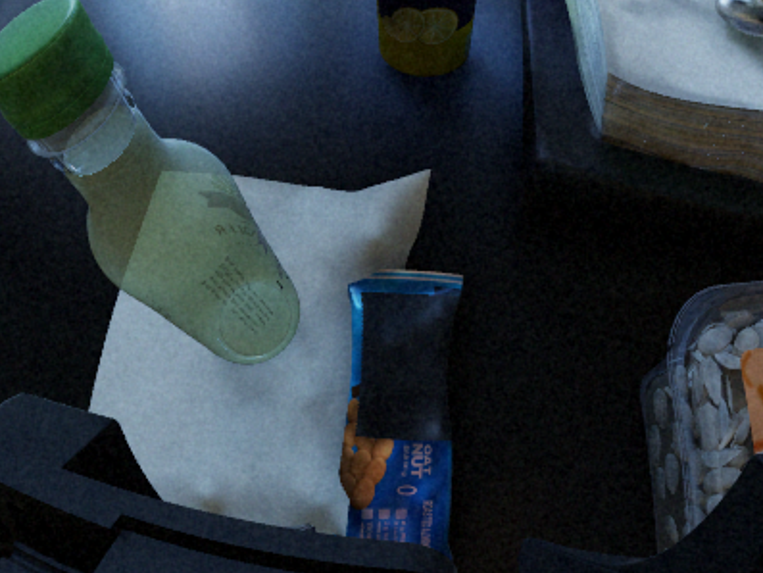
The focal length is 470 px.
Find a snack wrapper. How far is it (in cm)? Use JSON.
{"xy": [408, 483], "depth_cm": 17.0}
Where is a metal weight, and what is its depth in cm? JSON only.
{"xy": [729, 6], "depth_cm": 17.8}
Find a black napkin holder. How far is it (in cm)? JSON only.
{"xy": [592, 179], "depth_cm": 20.1}
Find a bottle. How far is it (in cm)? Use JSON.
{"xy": [196, 229], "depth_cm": 11.0}
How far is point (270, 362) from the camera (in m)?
0.199
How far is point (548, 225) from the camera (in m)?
0.231
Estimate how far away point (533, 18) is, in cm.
25.5
